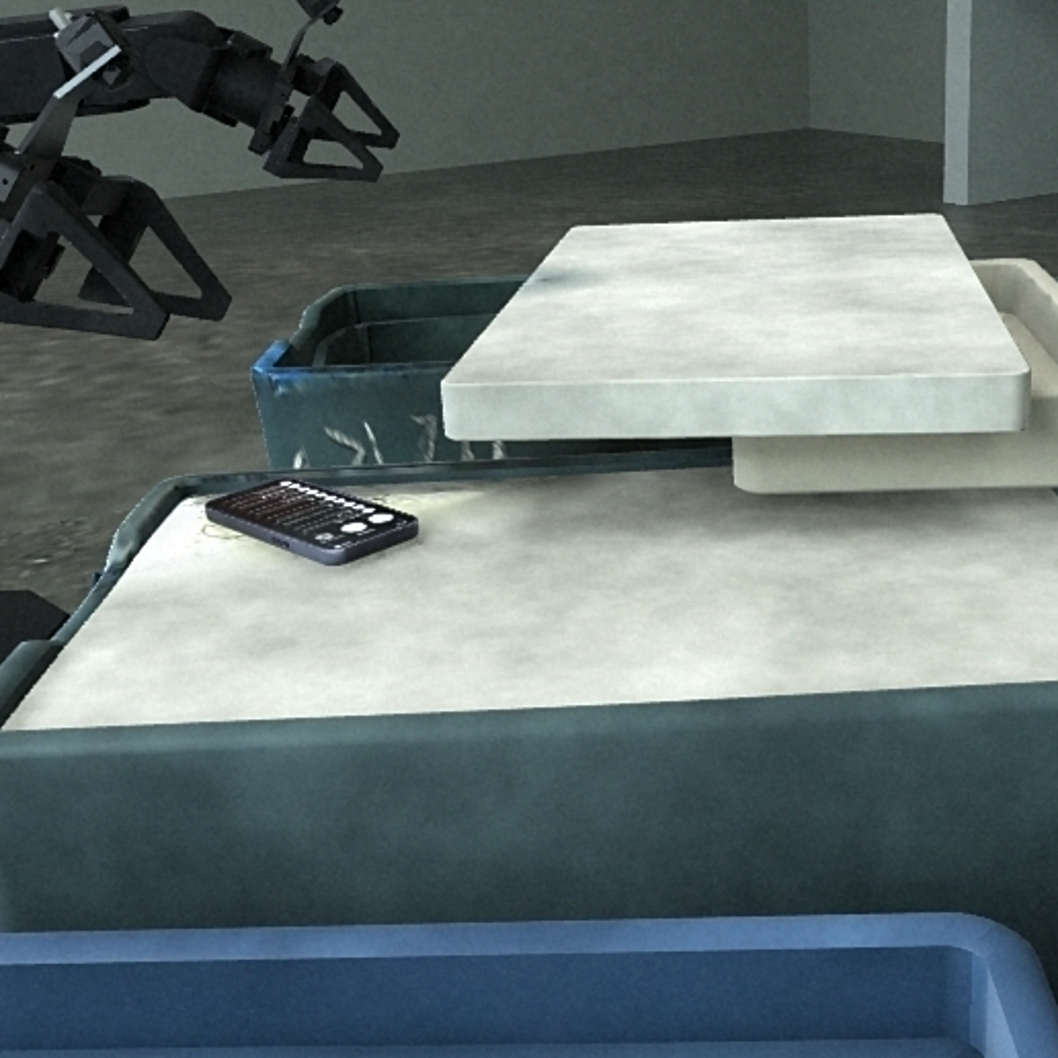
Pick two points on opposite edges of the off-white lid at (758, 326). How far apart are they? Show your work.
Physical span: about 33.7 cm
Endpoints: (483, 330), (1004, 323)
Span in pixels = sqrt((1004 - 483)^2 + (330 - 323)^2) = 521 px
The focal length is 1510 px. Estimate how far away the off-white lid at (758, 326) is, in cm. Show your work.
Distance = focal length * physical span / span in pixels = 1510 * 33.7 / 521 = 97.7 cm
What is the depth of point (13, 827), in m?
0.705
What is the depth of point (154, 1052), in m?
0.546
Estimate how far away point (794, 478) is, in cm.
94.9
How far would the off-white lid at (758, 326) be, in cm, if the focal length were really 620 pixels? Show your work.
Distance = focal length * physical span / span in pixels = 620 * 33.7 / 521 = 40.1 cm
